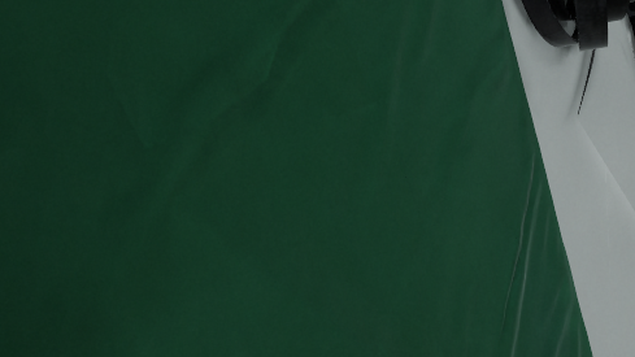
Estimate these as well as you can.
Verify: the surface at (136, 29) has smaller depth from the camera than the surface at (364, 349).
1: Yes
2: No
1: Yes
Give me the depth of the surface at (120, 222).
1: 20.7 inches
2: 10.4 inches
2: 10.4 inches
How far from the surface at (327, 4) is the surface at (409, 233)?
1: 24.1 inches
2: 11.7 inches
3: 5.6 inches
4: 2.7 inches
3: 5.6 inches
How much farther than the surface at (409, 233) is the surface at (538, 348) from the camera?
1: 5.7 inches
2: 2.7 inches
1: 5.7 inches
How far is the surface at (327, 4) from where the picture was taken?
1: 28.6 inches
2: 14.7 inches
2: 14.7 inches
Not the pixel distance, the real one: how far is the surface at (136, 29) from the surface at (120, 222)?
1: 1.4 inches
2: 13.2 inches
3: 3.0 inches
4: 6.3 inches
3: 3.0 inches
